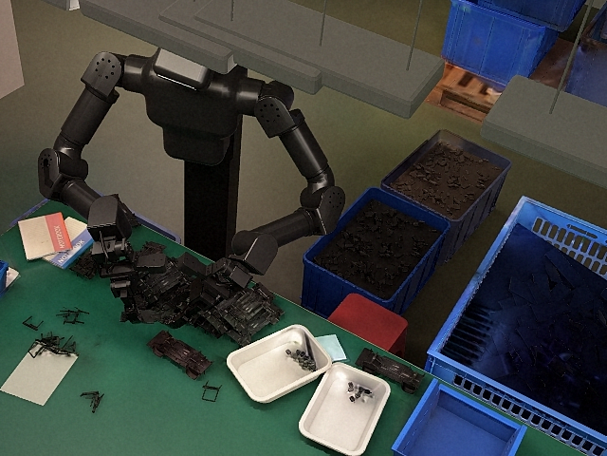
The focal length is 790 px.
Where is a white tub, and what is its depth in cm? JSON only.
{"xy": [260, 360], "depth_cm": 229.1}
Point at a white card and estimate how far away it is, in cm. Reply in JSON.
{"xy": [36, 379], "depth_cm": 216.9}
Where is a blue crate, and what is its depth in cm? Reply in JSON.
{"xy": [522, 215], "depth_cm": 286.4}
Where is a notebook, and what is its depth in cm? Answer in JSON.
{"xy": [35, 239], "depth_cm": 253.7}
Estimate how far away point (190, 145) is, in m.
2.231
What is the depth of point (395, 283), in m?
3.263
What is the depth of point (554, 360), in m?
2.453
